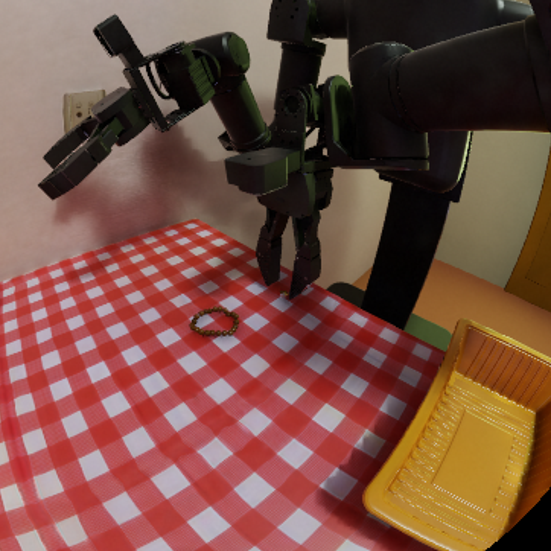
Prompt: Please tell me the depth of the orange plastic tray at <495, 384> as seen from the camera.
Response: ~0.260m

Prompt: How far away does the point at <422, 67> sit from the point where this was shot?
Response: ~0.144m

Prompt: How far off is the point at <426, 233> from whoever took this picture?
Response: ~0.581m

Prompt: Please compute the straight-line distance between the orange plastic tray at <495, 384> and the point at <426, 233>.
Response: ~0.404m

